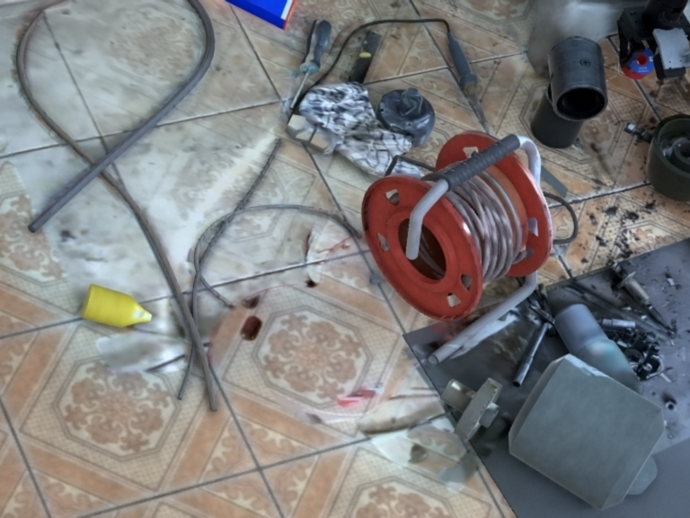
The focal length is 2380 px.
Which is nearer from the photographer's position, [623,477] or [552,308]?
[623,477]

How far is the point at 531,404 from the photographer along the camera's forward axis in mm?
3277

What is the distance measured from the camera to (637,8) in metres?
3.75

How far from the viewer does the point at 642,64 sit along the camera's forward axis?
381.9cm

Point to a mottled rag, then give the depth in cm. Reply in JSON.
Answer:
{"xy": [369, 155], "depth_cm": 363.5}

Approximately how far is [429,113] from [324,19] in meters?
0.24

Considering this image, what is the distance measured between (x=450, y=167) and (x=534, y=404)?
0.38 m

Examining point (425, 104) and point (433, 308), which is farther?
point (425, 104)

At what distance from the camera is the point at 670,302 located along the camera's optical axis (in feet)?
11.90

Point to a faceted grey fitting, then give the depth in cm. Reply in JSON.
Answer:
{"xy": [296, 129], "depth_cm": 362.6}

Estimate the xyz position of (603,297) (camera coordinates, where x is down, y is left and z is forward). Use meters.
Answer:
(0.058, -0.391, 3.604)

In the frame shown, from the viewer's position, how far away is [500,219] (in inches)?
132.26

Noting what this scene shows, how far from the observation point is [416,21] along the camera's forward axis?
12.675ft

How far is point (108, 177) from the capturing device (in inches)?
138.41

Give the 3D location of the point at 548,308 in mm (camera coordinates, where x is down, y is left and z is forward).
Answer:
(74, -303, 3548)

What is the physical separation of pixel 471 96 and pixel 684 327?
509mm

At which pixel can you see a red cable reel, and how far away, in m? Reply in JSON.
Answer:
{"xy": [426, 228], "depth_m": 3.490}

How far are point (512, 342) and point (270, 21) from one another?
2.221 ft

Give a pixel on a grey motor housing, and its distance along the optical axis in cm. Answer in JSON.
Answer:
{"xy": [567, 72], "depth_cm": 365.4}

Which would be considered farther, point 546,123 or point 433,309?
point 546,123

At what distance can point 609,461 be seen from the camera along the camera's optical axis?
324.9cm
